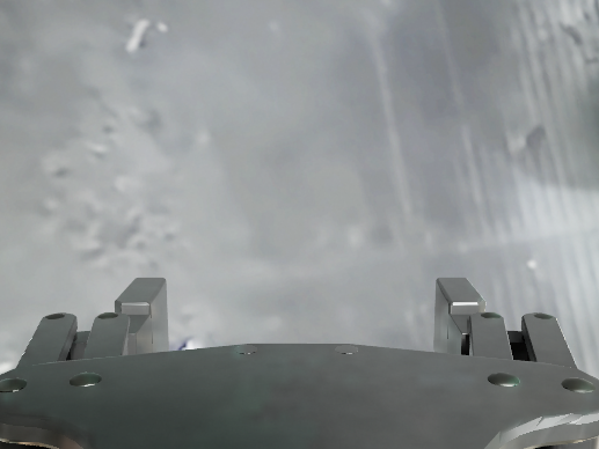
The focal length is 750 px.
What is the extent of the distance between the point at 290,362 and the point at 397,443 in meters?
0.029

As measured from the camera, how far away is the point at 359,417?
9.7 centimetres

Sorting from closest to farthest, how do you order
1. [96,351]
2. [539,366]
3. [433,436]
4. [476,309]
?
[433,436] → [539,366] → [96,351] → [476,309]

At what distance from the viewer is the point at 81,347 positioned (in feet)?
0.491

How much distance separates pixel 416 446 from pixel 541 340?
0.056 metres

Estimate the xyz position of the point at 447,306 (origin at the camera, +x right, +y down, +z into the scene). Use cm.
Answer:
(3.1, 1.7, 15.8)

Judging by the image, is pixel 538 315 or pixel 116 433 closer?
pixel 116 433

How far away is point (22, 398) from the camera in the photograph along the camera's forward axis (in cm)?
10.3

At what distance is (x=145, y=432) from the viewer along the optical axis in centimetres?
9.3

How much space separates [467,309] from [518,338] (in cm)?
1.2

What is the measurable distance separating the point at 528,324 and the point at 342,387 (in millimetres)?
55

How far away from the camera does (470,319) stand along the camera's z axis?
149 mm

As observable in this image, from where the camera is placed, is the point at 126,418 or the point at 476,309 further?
the point at 476,309

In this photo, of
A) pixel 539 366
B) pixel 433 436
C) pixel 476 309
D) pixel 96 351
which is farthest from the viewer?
pixel 476 309

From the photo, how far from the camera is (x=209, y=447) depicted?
0.293ft

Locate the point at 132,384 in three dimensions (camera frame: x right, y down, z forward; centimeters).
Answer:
(-2.4, 2.3, 10.7)

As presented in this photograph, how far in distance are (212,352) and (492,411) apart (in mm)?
44

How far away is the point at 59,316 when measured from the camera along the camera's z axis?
0.493 feet

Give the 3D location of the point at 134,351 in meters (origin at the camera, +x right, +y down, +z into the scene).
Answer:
(-0.032, 0.025, 0.147)

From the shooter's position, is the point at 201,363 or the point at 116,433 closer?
the point at 116,433

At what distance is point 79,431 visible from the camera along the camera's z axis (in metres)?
0.094

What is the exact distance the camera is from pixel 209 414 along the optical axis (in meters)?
0.098

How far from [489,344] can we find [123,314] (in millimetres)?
73
